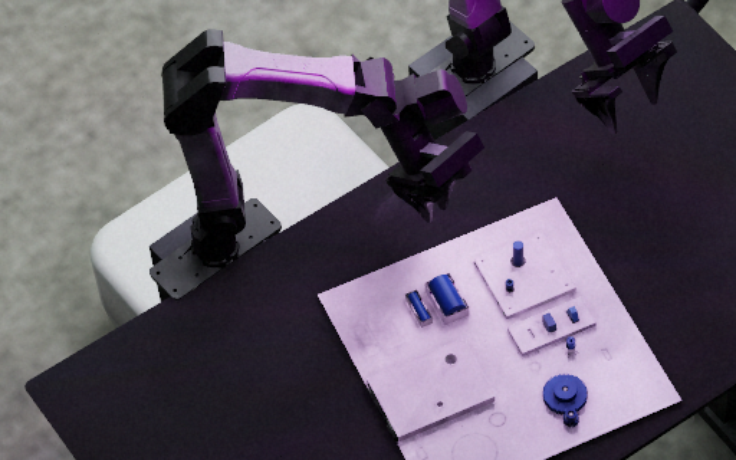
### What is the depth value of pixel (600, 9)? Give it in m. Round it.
3.4

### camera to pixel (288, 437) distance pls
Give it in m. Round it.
3.6

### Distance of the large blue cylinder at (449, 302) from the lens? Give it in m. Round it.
3.6

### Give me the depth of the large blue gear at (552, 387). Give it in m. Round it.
3.6

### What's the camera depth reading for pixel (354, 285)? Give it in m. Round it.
3.7

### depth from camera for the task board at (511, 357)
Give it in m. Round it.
3.6

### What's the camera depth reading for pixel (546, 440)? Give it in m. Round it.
3.6

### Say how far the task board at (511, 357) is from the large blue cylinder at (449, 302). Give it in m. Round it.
0.1

